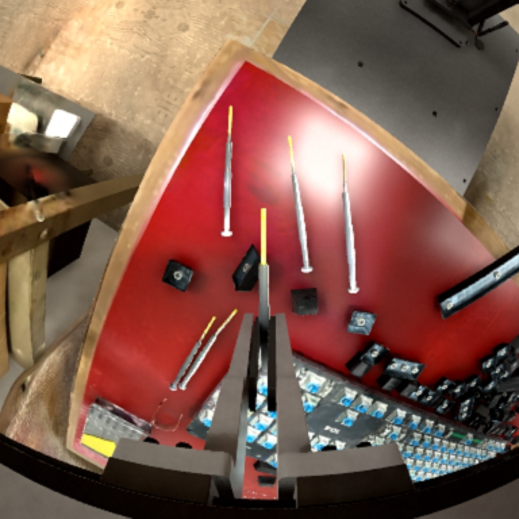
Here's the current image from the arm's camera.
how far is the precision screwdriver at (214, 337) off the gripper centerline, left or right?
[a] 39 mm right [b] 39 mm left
[b] 39 mm left

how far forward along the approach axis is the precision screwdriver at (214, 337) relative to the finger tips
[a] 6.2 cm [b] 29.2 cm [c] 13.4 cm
[a] 6.2 cm

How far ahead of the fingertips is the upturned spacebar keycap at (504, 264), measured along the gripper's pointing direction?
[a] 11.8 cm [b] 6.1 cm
[b] 6.1 cm

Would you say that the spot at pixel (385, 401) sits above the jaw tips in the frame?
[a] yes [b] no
[b] no

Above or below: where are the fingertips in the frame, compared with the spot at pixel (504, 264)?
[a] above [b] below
[b] below

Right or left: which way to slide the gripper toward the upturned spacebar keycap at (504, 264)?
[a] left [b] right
[b] right

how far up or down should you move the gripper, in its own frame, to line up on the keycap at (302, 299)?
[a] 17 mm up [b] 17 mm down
[b] 17 mm down

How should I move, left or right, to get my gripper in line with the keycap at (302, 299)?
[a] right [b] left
[a] right

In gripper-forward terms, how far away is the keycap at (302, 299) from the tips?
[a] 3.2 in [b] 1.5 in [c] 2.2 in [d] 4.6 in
[c] 2.2 in

